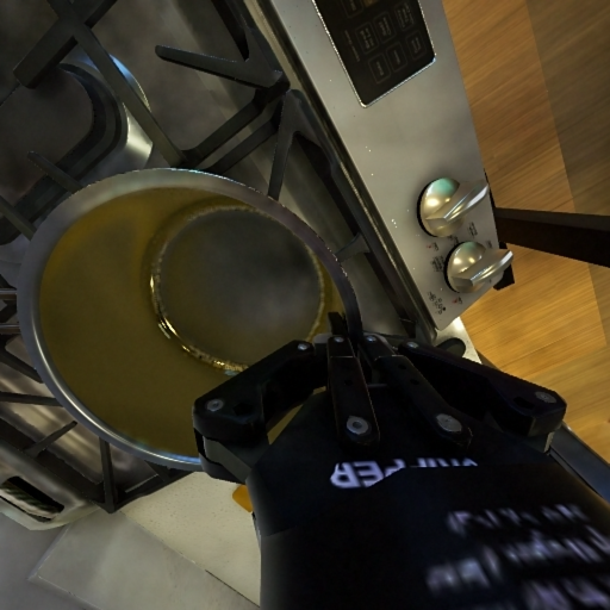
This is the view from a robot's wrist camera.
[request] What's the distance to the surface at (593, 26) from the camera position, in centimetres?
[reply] 90.2 cm
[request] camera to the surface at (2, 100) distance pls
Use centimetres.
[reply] 25.8 cm
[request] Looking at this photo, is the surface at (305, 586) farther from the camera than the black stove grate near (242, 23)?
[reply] no
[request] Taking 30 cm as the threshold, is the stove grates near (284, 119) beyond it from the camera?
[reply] no
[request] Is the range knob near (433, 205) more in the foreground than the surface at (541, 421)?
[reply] no
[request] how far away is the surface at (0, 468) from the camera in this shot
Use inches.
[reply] 13.0 in
